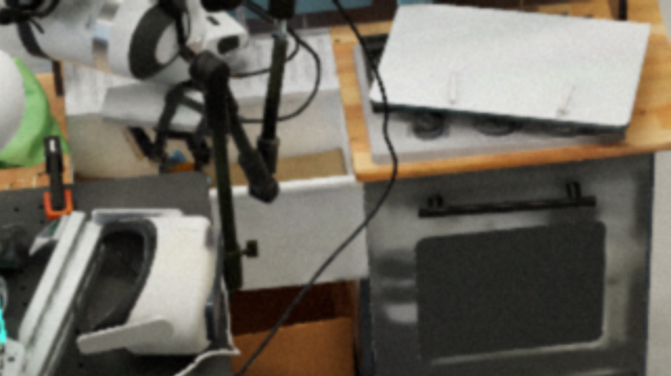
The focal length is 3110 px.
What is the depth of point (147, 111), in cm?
348.9
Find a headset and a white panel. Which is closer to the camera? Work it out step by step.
Headset: pixel (157, 324), depth: about 305.4 cm
White panel: pixel (460, 78), depth: about 359.5 cm
Compare the depths: 305.4 < 359.5
Answer: headset
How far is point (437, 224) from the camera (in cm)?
362.9
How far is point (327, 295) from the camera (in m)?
3.942
